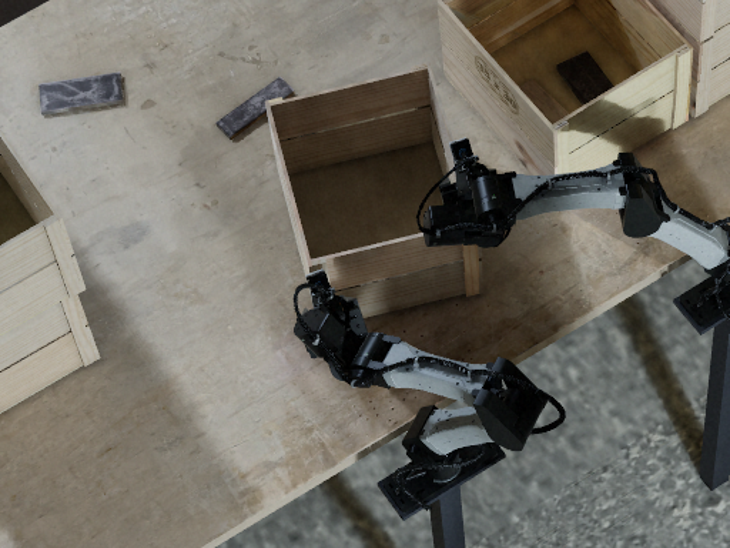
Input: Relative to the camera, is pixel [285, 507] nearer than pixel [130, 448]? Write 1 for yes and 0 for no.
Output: 0
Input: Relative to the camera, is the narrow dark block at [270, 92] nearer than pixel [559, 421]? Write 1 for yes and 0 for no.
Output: 0
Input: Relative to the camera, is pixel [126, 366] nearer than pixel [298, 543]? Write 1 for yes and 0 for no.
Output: 1
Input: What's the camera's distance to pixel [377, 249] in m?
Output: It's about 4.1 m away.
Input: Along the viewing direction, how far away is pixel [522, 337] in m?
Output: The depth is 4.3 m.
